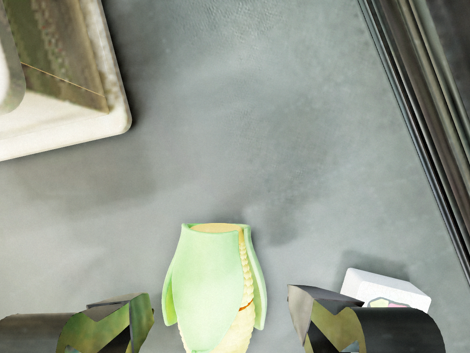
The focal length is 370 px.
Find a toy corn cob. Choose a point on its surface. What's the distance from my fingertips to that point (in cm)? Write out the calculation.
Where the fingertips would meet: pixel (221, 297), depth ≈ 17.4 cm
Toy corn cob: pixel (223, 277), depth ≈ 16.3 cm
Ahead = object depth − fingertip depth = 16.3 − 17.4 = -1.1 cm
Right of the fingertips ≈ 0.1 cm
Down from the fingertips ≈ -1.2 cm
Straight-line distance = √(ahead² + right² + down²) = √((-1.1)² + 0.1² + (-1.2)²) = 1.6 cm
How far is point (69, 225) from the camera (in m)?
0.201
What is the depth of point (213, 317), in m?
0.163
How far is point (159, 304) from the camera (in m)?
0.208
